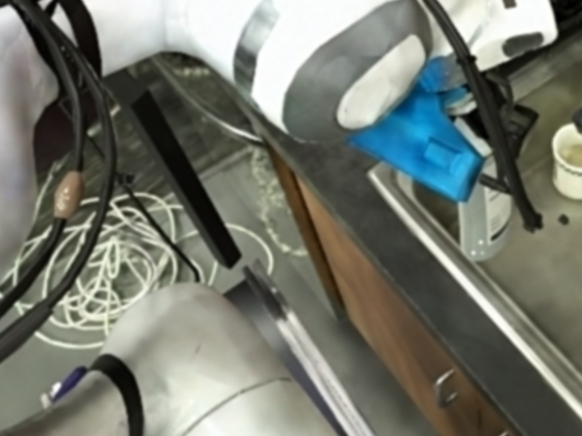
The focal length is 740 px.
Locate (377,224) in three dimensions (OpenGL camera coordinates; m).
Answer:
(0.111, -0.006, -0.939)

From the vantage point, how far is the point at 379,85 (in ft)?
1.433

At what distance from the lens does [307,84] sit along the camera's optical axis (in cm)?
41.9

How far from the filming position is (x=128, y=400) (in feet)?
1.621

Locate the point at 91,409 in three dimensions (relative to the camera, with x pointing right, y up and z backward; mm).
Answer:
(-110, -108, -485)

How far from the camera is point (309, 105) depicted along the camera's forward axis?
426mm

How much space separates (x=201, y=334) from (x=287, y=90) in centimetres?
20.3

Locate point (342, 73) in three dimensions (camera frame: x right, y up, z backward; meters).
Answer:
(0.030, 0.082, -0.416)

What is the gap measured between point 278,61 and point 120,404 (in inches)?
8.95

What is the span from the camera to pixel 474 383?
32.67 inches

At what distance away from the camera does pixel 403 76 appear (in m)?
0.445

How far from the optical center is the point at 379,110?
0.453 metres

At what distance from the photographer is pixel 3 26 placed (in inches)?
16.14

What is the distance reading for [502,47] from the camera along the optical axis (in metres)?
0.505

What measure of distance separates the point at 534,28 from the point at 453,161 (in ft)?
0.366
